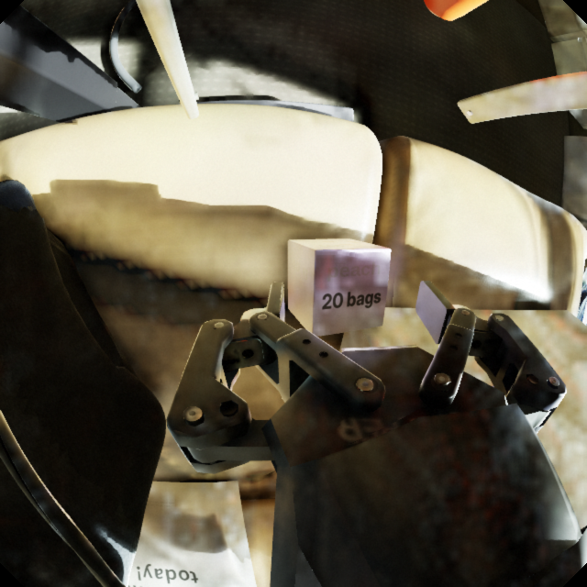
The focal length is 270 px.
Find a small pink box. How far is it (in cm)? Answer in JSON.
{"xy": [331, 296], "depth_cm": 16.4}
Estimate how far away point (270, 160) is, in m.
0.184
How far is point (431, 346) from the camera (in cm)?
18.7
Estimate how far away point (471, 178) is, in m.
0.223
